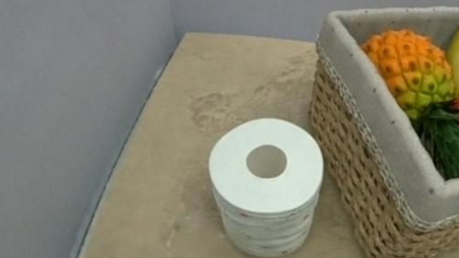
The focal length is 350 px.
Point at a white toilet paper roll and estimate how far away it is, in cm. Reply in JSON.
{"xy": [262, 171], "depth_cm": 37.5}
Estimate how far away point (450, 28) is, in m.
0.413
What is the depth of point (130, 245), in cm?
40.1
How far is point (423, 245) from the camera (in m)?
0.336
